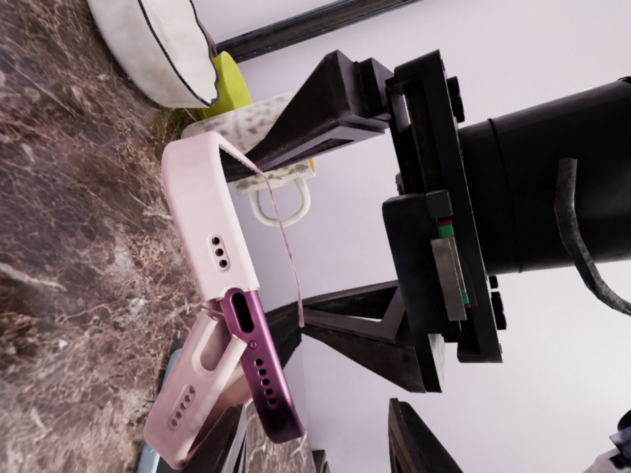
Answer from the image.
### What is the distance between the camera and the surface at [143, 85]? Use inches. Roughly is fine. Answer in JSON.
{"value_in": 11}

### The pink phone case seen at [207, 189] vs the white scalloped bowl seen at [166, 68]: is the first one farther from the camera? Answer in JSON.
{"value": false}

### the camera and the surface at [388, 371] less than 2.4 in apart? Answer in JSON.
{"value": false}

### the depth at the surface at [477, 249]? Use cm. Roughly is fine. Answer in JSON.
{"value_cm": 10}

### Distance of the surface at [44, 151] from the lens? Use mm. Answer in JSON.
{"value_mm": 173}

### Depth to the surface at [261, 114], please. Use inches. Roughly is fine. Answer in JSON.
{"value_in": 12}

